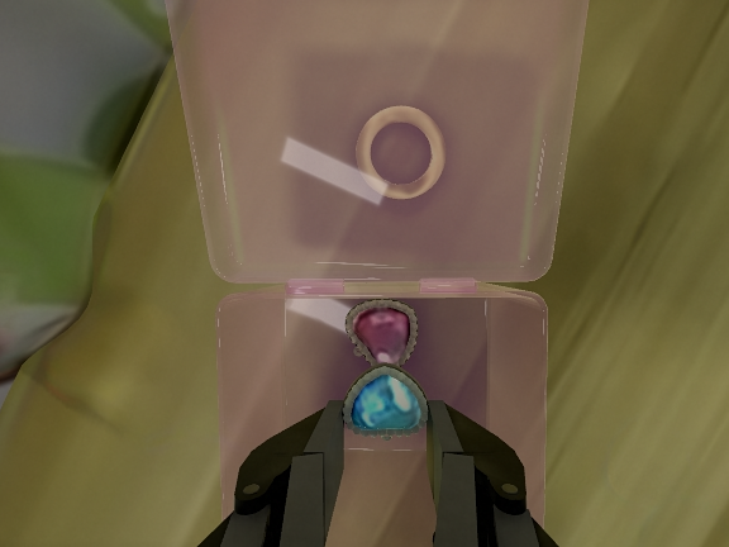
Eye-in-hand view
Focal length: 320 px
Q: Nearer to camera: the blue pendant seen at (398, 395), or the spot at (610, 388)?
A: the blue pendant seen at (398, 395)
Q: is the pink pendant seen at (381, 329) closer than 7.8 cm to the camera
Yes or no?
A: no
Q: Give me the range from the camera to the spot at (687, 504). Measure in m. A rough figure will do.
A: about 0.14 m
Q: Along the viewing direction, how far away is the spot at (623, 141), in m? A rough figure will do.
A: about 0.13 m
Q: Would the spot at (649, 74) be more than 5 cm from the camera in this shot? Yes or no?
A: yes
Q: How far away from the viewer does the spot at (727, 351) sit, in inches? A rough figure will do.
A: about 5 in
